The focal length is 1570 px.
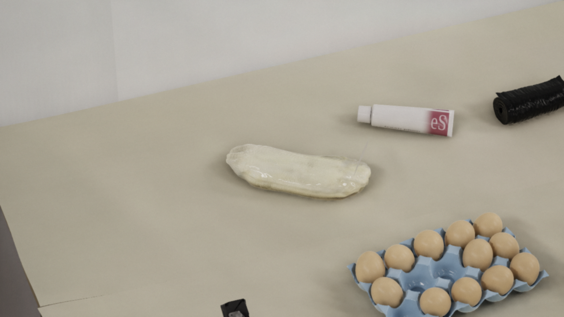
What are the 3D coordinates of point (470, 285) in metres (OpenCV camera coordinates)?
(0.250, 0.169, 2.081)

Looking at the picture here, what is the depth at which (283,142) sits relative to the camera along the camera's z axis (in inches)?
94.23

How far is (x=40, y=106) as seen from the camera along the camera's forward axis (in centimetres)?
241.9

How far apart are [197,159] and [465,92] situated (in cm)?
45.1

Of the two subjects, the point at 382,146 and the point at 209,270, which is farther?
the point at 382,146

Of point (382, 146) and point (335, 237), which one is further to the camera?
point (382, 146)

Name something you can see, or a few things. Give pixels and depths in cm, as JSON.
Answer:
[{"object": "brown egg", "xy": [461, 289], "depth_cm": 208.0}, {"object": "black roll", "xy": [516, 102], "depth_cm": 241.2}, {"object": "white container", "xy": [440, 124], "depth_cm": 239.6}]

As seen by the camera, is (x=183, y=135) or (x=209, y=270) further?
(x=183, y=135)

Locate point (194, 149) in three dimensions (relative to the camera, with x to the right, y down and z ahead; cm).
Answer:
(-13.3, -1.4, 238.1)

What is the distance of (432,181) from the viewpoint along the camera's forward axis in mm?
2326

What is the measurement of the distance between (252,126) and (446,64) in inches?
13.81

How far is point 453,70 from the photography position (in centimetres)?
253.4

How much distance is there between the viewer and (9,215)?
7.427 ft

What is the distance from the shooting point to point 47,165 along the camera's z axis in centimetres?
234.8

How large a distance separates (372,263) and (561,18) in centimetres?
73.7

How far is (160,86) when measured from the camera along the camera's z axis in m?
2.482

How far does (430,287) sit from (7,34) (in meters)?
0.727

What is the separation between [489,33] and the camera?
8.569 feet
